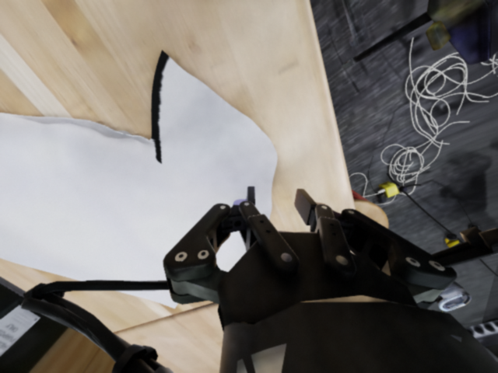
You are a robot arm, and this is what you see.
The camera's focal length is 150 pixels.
Relative to the hand, does point (x=4, y=242) fall on the left or right?
left

Is point (x=1, y=235) less than 20 cm from the gripper's fingertips?
no

What side-to-side motion aligns the claw with point (x=494, y=8)? Report lengths in cm.
23 to the right

Tool frame: point (x=4, y=242)'s up/down offset from the tool axis? Report lengths in cm.
9 down

Gripper vs point (x=494, y=8) in the camera picture: move up or move down to point straight at it?
up

